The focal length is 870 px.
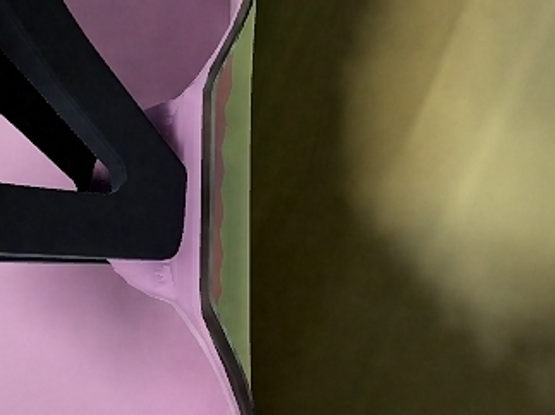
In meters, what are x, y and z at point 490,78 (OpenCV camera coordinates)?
(0.062, -0.039, 0.259)

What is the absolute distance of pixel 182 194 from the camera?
148 mm

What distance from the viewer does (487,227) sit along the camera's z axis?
0.254m

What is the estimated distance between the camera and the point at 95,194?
0.136 m

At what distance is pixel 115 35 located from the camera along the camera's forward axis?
28.4cm

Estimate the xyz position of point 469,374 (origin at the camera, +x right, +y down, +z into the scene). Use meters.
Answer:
(0.054, 0.046, 0.250)

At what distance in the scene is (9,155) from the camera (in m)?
0.301

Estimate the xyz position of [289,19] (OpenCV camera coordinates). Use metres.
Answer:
(0.004, -0.061, 0.281)

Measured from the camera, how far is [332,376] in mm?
262

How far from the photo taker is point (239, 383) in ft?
0.511

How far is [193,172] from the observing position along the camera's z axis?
14.8 centimetres

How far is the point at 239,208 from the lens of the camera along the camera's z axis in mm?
186
